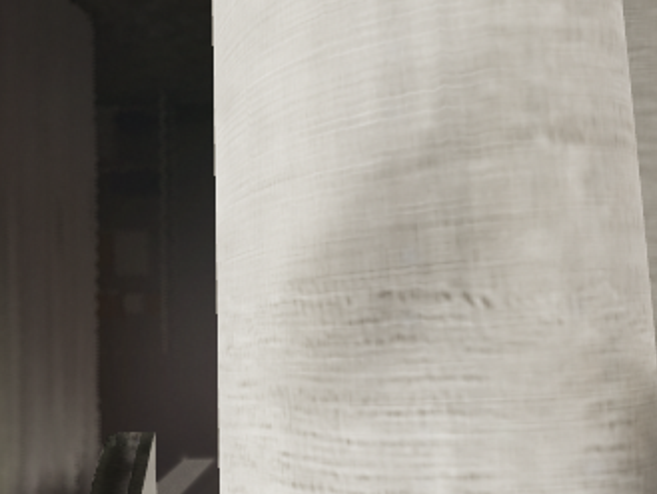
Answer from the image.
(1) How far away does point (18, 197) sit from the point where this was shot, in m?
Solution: 1.302 m
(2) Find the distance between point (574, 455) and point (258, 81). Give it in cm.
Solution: 8.2 cm
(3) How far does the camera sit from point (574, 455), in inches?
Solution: 5.9 in
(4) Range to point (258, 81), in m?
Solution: 0.181 m
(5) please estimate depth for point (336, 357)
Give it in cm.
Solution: 16.3 cm
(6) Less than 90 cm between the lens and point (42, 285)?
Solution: No
